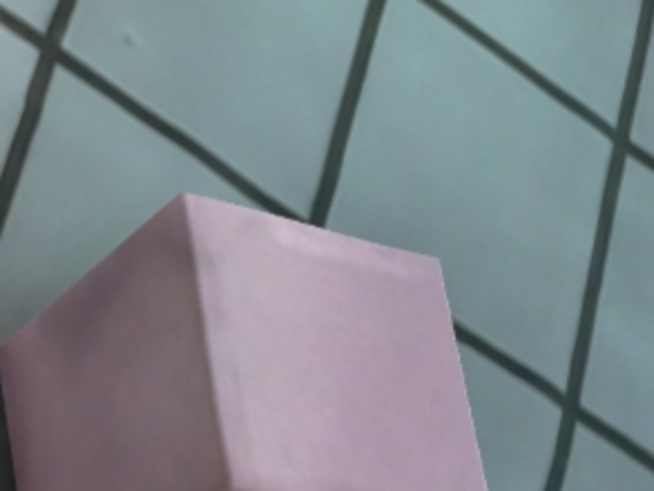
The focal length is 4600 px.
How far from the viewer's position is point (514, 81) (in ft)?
1.895

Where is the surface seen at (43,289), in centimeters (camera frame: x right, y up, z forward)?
(-3.1, -0.5, 50.6)

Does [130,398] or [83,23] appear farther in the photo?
[83,23]

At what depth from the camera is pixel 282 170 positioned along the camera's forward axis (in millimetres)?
542

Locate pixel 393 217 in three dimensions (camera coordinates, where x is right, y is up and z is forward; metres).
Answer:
(0.008, 0.003, 0.550)

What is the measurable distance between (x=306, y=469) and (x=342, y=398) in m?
0.012

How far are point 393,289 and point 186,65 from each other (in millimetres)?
63

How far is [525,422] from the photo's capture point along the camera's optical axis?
0.545 meters

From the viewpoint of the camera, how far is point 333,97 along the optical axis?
1.819 feet

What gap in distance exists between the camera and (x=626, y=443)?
556 millimetres

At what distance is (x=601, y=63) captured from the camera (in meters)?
0.591

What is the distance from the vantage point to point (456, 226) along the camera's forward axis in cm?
55.7

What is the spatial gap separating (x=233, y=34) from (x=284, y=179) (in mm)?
20

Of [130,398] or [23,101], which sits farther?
[23,101]

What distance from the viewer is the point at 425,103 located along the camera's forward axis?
1.853 feet

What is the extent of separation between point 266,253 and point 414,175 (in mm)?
82

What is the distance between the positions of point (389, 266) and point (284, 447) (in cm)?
3.2

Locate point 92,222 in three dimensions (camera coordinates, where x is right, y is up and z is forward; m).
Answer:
(-0.026, 0.003, 0.516)

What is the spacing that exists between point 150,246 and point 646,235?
119 millimetres

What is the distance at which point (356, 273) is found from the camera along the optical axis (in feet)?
1.588
